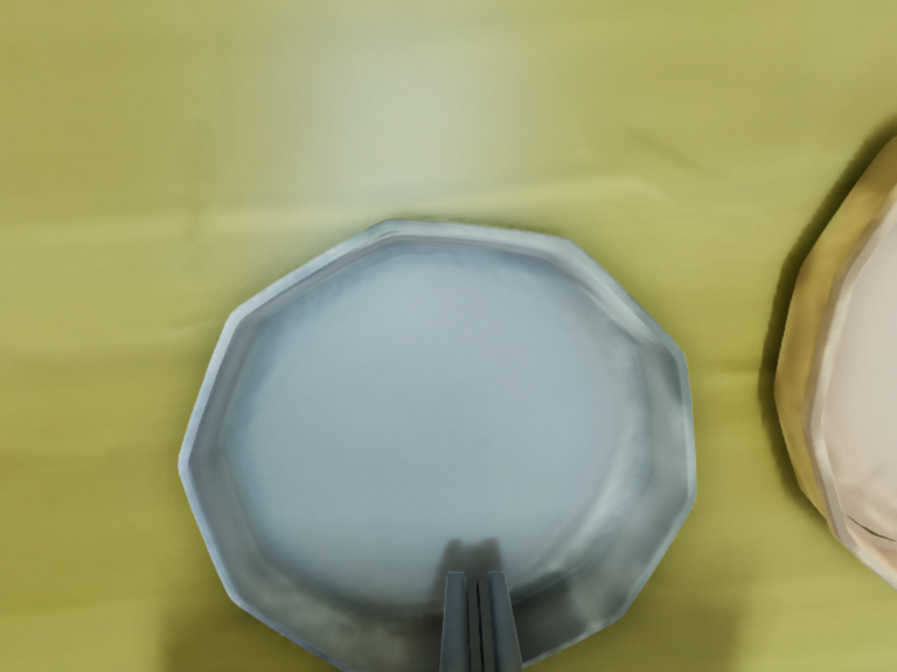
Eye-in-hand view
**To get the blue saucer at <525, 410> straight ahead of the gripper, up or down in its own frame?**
up

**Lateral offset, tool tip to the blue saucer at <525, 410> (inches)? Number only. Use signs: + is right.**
0.5

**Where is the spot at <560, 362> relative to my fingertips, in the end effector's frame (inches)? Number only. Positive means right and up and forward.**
0.8, 2.2, 0.8

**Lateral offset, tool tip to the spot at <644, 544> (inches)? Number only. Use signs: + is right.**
1.6

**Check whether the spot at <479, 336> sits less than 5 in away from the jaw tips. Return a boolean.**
true

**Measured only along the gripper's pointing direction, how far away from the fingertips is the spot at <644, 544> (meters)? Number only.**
0.007

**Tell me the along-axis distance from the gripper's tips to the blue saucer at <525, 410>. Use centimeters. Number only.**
1.8

